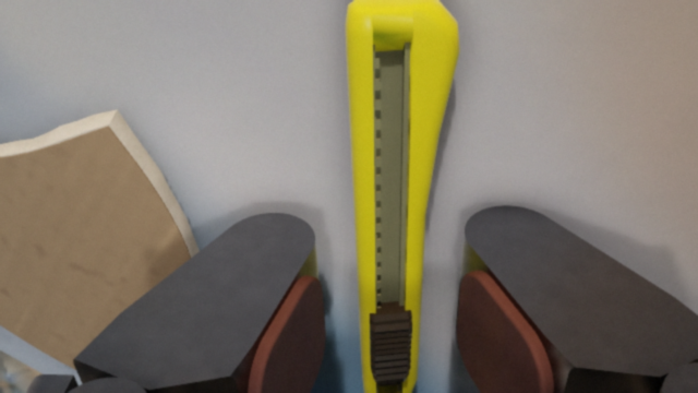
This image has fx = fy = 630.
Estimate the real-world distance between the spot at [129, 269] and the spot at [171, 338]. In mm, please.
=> around 55 millimetres
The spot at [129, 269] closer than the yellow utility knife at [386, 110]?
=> no
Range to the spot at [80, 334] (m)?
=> around 0.181 metres
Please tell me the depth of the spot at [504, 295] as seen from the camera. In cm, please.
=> around 12.3 centimetres
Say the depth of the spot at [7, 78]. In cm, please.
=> around 14.0 centimetres
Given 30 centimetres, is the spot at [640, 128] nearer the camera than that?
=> yes
